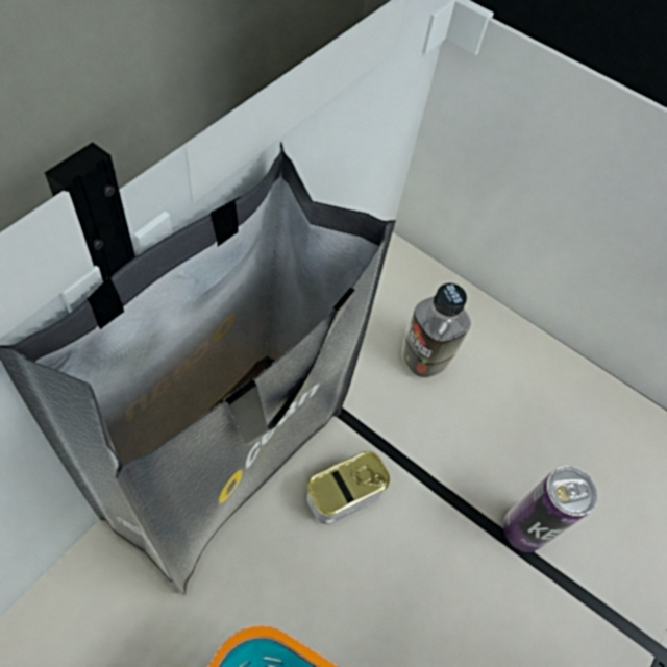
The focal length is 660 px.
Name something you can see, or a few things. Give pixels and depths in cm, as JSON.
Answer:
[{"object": "drink can", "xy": [547, 499], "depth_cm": 70.3}, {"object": "dark bottle", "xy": [435, 328], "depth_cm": 83.1}, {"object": "gray bag", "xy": [229, 375], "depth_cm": 85.0}]

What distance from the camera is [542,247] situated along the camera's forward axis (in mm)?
898

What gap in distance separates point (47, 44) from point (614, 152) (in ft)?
3.82

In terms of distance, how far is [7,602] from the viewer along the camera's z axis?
0.72 m

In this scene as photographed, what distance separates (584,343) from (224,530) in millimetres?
571

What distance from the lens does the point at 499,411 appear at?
36.20 inches

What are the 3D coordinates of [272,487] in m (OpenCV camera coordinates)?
(-0.077, 0.193, 0.830)

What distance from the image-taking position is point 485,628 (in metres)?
0.77

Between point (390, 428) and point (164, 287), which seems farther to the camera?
point (390, 428)

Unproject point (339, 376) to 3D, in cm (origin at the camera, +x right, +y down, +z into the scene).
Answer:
(0.6, 4.9, 74.6)

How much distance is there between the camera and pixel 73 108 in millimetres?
1514

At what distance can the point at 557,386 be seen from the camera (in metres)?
0.95

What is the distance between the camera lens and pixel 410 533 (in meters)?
0.82

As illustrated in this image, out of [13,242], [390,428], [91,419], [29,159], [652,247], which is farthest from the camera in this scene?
[29,159]

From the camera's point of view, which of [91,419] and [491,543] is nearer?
[91,419]

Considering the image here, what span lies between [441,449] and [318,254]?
38.3 cm

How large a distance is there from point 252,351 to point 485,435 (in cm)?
33.3

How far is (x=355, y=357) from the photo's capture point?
0.75 metres
